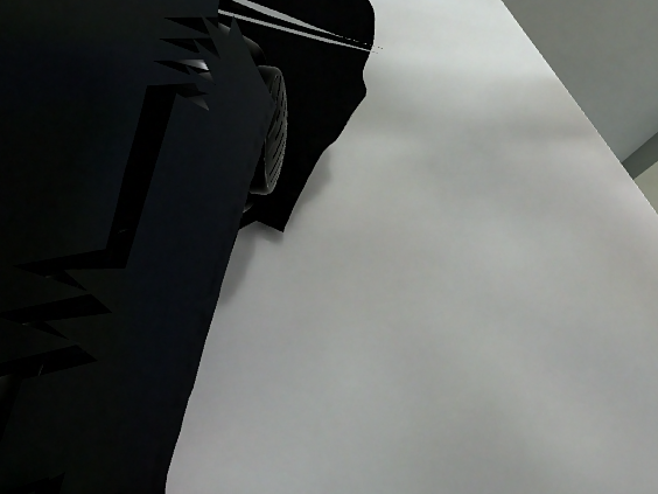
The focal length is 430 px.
Need depth of the spot at (210, 151) from the camera. Report lengths in cm. Answer in a sentence.
=> The spot at (210, 151) appears at a camera distance of 10.7 cm.
Is the spot at (159, 108) farther from the camera than the spot at (107, 376), or is it the other way around? Answer in a sentence.
=> Checking the spot at (159, 108) against the spot at (107, 376), the farther from the camera turns out to be the spot at (159, 108).
Give me the depth of the spot at (120, 176). Report lengths in cm. Answer in a sentence.
=> In camera coordinates, the spot at (120, 176) has a depth of 8.0 cm.
The spot at (202, 157) closer than 4 cm to the lens?
=> No.
At what distance from the camera does the spot at (274, 217) appear? Report lengths in cm. Answer in a sentence.
=> The spot at (274, 217) lies at roughly 20.9 cm from the camera.
How far off is the spot at (107, 376) from the spot at (202, 157)? Report lengths in cm. Answer in a sentence.
=> Measured in 3D, the distance from the spot at (202, 157) to the spot at (107, 376) is 5.4 cm.
